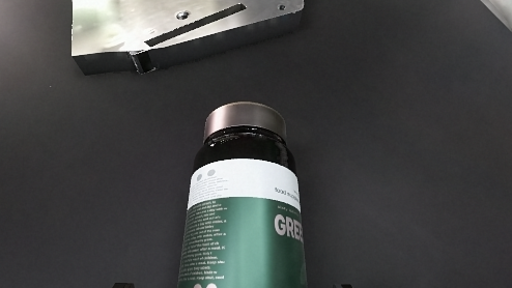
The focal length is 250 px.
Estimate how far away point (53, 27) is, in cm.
27.9
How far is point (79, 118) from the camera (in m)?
0.22
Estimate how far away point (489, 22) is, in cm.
28.6
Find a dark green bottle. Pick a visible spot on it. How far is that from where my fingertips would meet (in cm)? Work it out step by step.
Where the fingertips would meet: pixel (234, 280), depth ~ 12.3 cm
Dark green bottle: pixel (256, 196), depth ~ 11.7 cm
Forward = object depth - fingertip depth = 11.7 - 12.3 = -0.6 cm
Right of the fingertips ~ 1.0 cm
Down from the fingertips ~ -4.1 cm
Distance = sqrt(forward**2 + right**2 + down**2) = sqrt((-0.6)**2 + 1.0**2 + (-4.1)**2) = 4.3 cm
